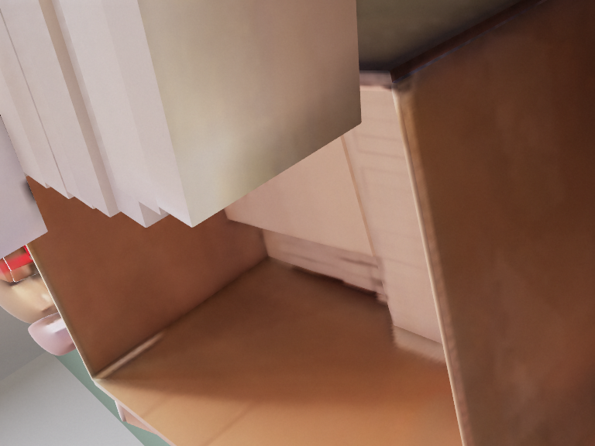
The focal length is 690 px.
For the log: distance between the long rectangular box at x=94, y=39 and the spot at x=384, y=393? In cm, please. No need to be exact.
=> Looks like 63 cm.
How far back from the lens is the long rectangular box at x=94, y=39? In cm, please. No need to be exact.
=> 13 cm.
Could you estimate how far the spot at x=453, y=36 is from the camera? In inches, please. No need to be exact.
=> The camera is 11 in from the spot at x=453, y=36.
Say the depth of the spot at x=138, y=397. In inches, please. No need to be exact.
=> 32 in.
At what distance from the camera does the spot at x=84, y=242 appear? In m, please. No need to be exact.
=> It's roughly 0.84 m from the lens.
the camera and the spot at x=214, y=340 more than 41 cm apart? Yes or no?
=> yes
